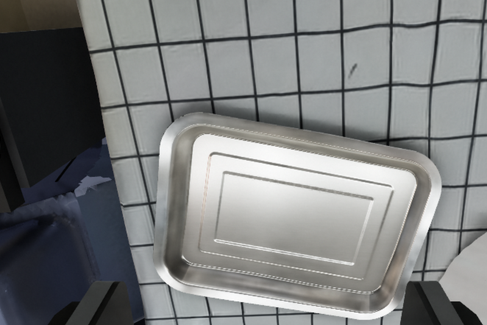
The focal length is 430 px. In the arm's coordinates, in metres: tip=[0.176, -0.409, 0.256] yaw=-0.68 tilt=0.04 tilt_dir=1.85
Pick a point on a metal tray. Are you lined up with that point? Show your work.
Metal tray: at (330, 219)
Spot straight below the gripper: (284, 102)
Offset right in the image: about 0.046 m
Offset up in the image: about -0.113 m
Image right, in the arm's axes = (cos(yaw), sin(yaw)) = (cos(-0.68), sin(-0.68)) = (0.778, -0.629)
Image up, in the arm's axes = (-sin(yaw), cos(yaw)) = (0.629, 0.778)
Move = offset right * image right + offset up * image up = 0.046 * (0.778, -0.629) + (-0.113) * (0.629, 0.778) = (-0.035, -0.117) m
New position = tip + move = (0.176, -0.409) + (-0.035, -0.117) = (0.141, -0.526) m
Length of the move = sqrt((-0.035)^2 + (-0.117)^2) = 0.122 m
Lined up (within 0.02 m)? 0.122 >= 0.02, so no
